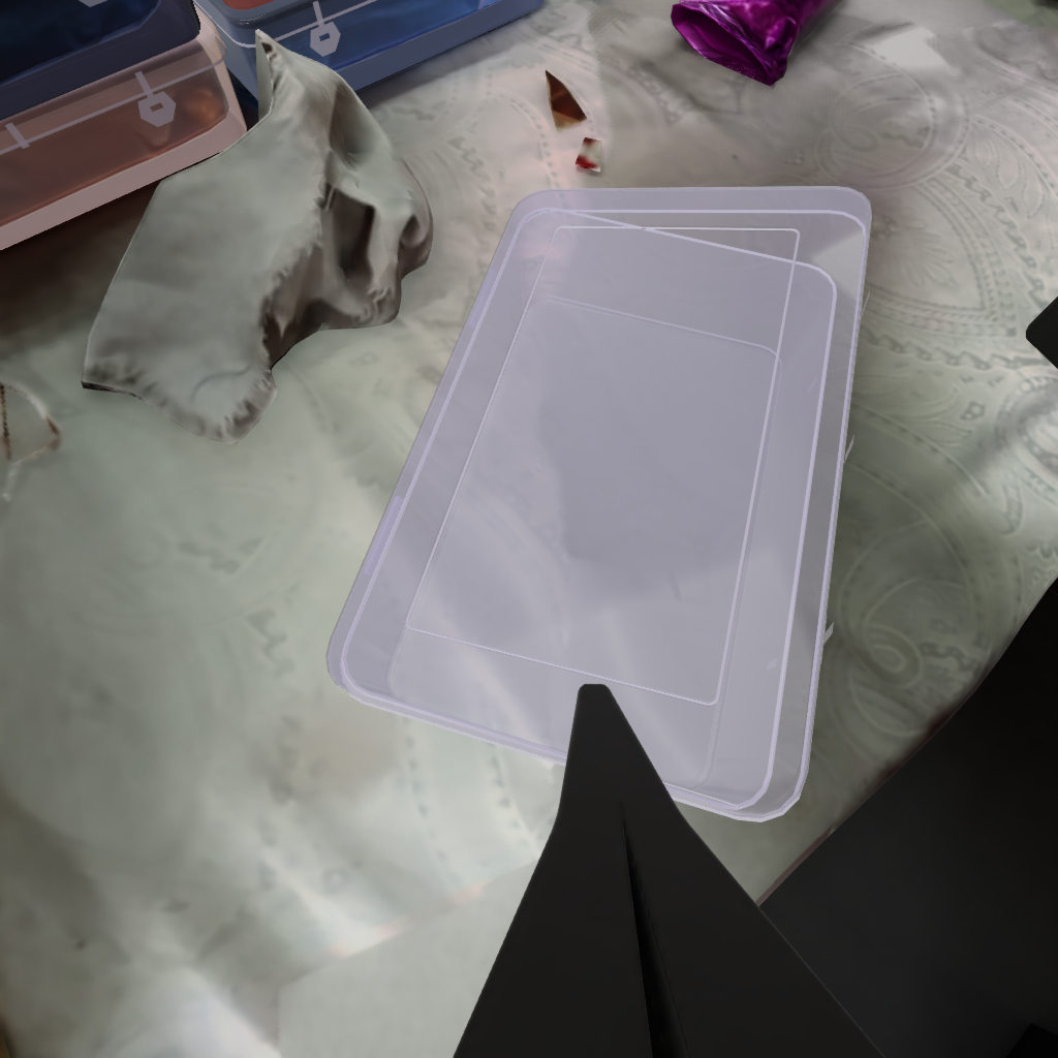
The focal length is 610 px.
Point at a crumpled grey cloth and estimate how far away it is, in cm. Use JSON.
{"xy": [193, 274], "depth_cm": 19.4}
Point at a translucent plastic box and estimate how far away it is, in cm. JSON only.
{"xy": [560, 518], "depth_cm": 13.7}
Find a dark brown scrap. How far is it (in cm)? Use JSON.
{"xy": [566, 104], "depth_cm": 26.8}
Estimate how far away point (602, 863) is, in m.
0.07
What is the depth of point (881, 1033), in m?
0.33
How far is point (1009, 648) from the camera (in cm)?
41.2
